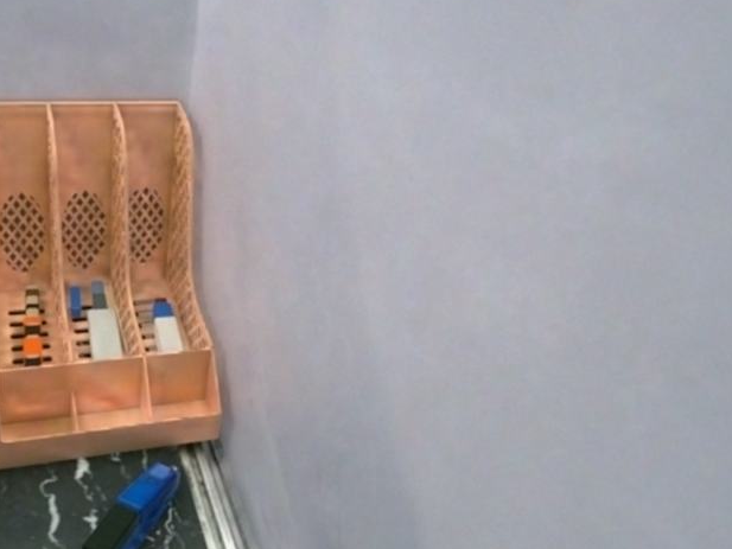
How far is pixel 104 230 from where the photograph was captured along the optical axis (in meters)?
1.048

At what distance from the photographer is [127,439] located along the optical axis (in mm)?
869

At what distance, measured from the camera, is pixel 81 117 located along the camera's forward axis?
946 mm

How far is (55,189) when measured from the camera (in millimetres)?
883

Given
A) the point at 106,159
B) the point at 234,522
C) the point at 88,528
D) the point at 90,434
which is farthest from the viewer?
the point at 106,159

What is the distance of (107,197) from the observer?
102.0 cm

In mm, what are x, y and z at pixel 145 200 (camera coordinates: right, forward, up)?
(-300, 1046, 100)

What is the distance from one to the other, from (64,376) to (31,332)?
5.58 inches

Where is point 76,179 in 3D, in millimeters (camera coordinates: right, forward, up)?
(-375, 988, 123)

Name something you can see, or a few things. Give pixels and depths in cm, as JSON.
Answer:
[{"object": "blue white box", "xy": [160, 314], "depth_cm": 102.9}]

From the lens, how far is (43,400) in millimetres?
862

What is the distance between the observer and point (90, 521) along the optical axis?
798mm

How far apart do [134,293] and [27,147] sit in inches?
10.19

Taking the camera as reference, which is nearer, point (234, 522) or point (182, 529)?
point (182, 529)

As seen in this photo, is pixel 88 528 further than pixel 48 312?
No

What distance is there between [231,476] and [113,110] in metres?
0.473

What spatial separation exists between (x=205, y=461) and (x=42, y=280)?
0.362 meters

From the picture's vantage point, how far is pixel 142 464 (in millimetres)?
872
